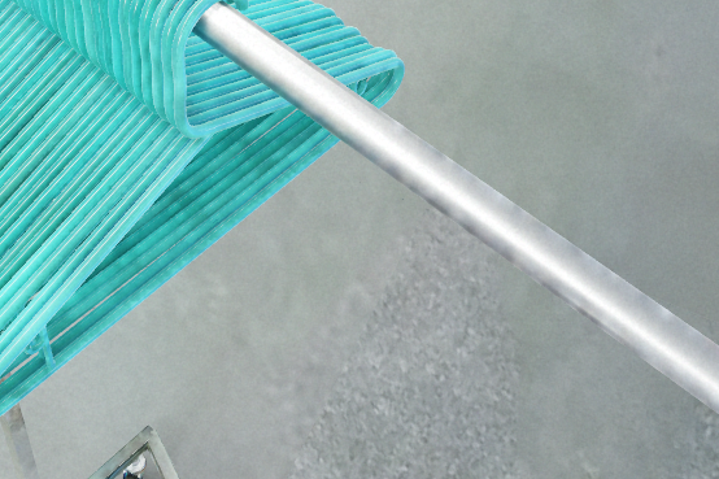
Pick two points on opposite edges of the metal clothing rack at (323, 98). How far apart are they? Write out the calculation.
Actual span ≈ 2.5 cm
Edge pixels: (502, 257), (532, 216)
Span in pixels = √((532 - 502)² + (257 - 216)²) = 51 px
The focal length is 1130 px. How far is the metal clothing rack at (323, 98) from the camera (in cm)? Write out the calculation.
Distance from the camera = focal length · actual span / span in pixels = 1130 · 2.5 / 51 = 55.4 cm
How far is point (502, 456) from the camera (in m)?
2.20
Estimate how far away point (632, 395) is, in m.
2.30
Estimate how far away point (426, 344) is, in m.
2.36
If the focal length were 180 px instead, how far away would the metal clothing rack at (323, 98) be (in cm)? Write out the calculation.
Distance from the camera = focal length · actual span / span in pixels = 180 · 2.5 / 51 = 8.8 cm
